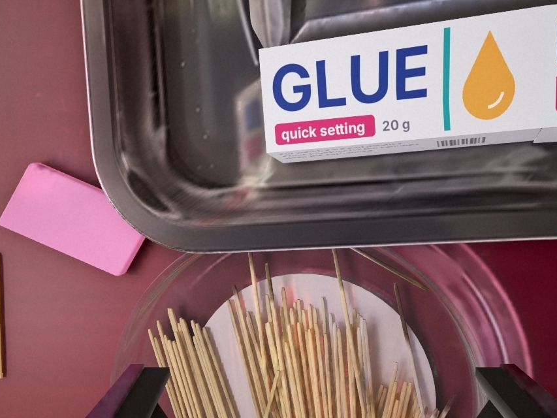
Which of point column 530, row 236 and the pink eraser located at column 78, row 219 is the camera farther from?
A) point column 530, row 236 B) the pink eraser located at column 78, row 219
B) the pink eraser located at column 78, row 219
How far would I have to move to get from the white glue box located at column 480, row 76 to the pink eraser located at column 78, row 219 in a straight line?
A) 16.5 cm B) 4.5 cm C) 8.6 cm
A) 16.5 cm
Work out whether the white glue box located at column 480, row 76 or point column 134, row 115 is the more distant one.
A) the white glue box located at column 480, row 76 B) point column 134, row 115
B) point column 134, row 115
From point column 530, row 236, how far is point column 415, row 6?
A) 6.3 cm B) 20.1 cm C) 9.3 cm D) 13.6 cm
C) 9.3 cm
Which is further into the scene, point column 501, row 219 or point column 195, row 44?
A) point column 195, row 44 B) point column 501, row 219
A) point column 195, row 44
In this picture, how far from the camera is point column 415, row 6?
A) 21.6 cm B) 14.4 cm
A) 21.6 cm
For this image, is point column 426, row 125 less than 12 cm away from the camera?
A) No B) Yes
A) No
